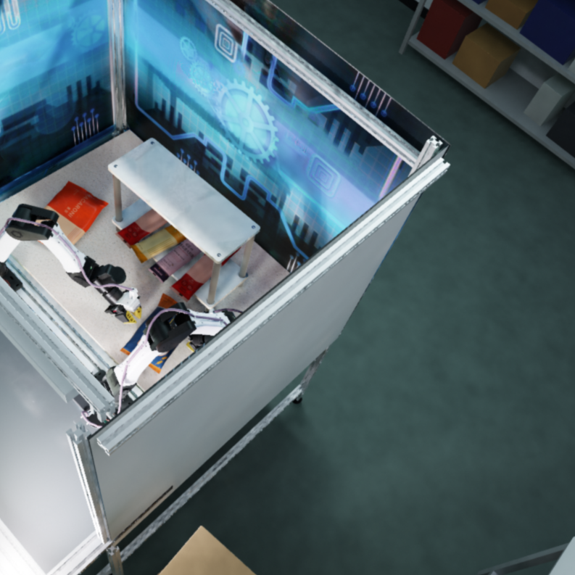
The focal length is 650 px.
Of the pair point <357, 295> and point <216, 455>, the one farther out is point <216, 455>.
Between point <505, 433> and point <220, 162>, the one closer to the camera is point <220, 162>.
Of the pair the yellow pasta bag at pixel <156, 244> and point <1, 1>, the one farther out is the yellow pasta bag at pixel <156, 244>.
